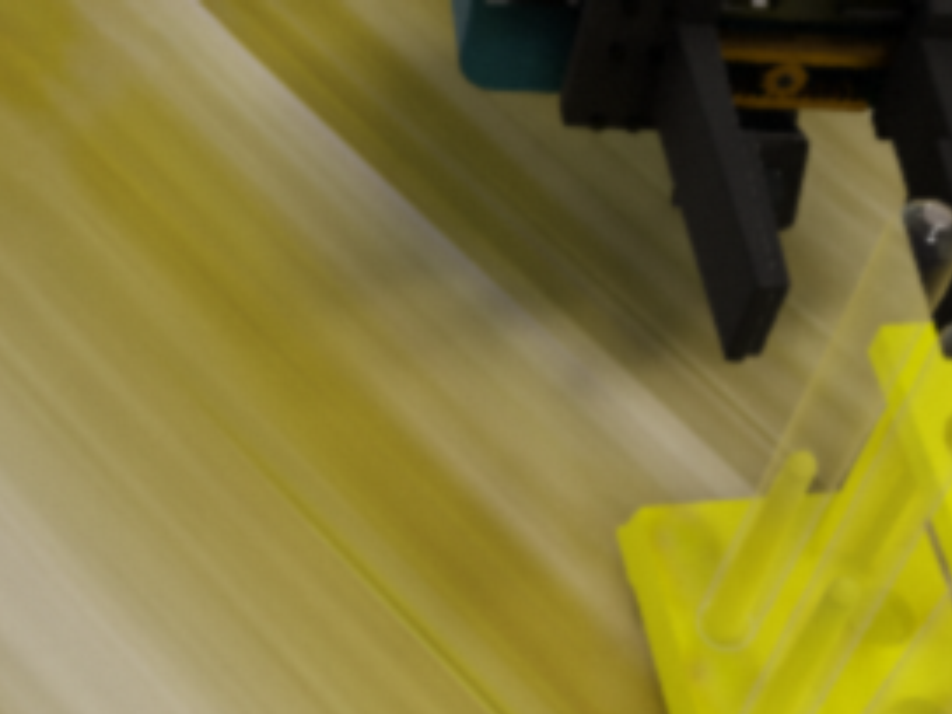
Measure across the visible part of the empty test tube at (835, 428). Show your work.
Real size ~ 1.4 cm
Edge pixels: (798, 409), (860, 442)
Size in pixels = sqrt((860 - 798)**2 + (442 - 409)**2) = 70 px
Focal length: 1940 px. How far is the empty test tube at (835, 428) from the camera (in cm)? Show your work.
Depth = focal length * real size / size in pixels = 1940 * 1.4 / 70 = 38.8 cm
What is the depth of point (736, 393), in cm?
53.5
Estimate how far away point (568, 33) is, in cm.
41.9
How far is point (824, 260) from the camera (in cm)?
57.0
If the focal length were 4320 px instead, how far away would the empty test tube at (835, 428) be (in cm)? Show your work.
Depth = focal length * real size / size in pixels = 4320 * 1.4 / 70 = 86.4 cm
